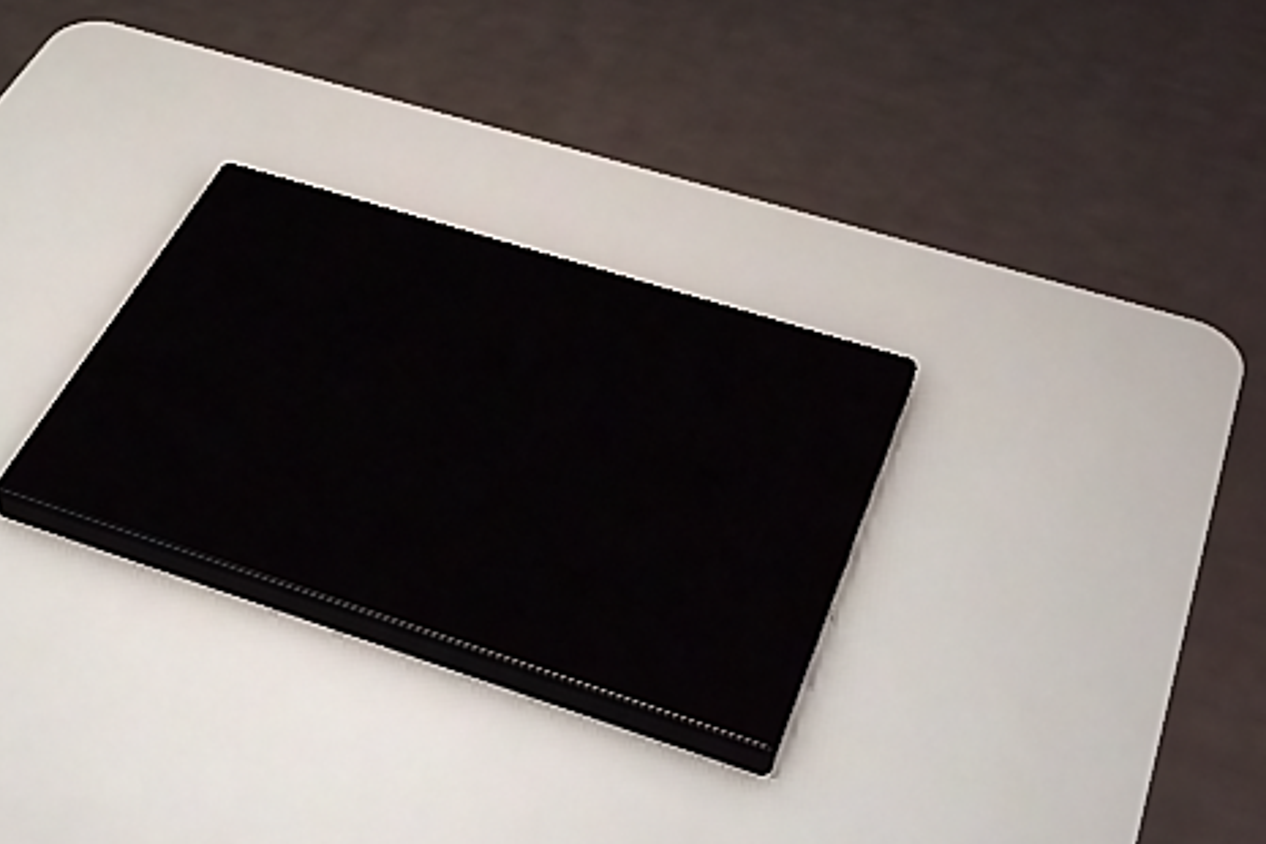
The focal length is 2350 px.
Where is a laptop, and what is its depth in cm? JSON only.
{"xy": [401, 382], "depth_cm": 114.8}
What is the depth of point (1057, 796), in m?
1.012
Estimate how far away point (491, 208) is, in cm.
127.1
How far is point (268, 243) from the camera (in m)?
1.217
